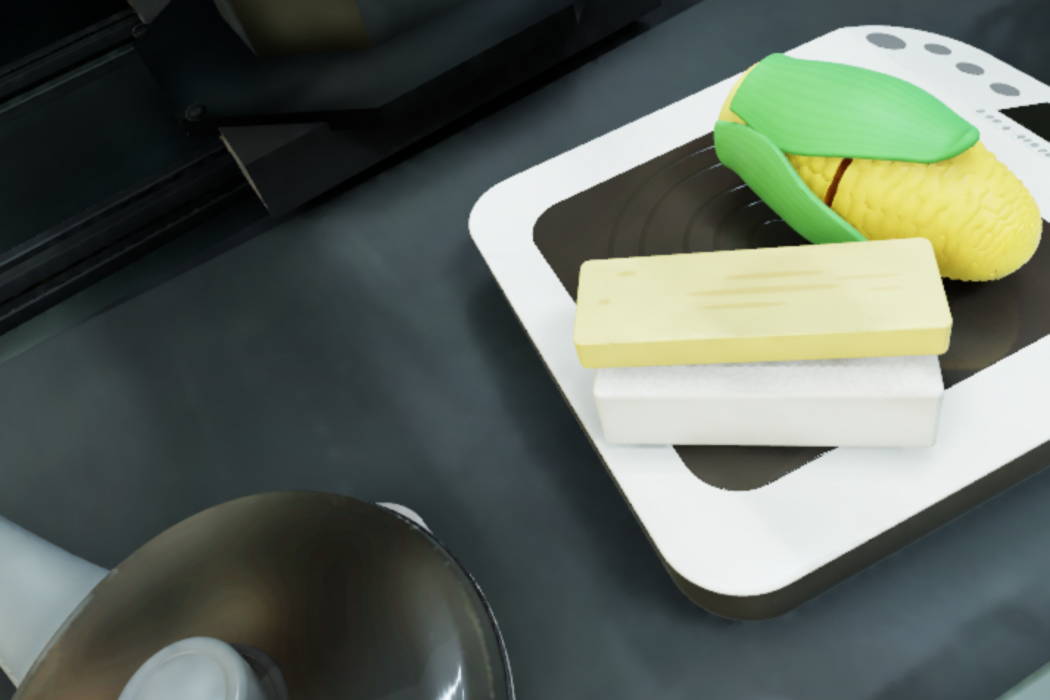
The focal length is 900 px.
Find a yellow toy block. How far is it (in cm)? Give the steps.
Location: (766, 304)
Opposite edges: (575, 311), (945, 295)
Apparent size = sqrt((945 - 575)^2 + (311 - 295)^2) = 370 px
Actual size: about 7.5 cm
Depth = focal length * actual size / apparent size = 900 * 7.5 / 370 = 18.2 cm
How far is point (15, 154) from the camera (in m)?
0.442
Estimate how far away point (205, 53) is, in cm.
37.9
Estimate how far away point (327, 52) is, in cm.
35.6
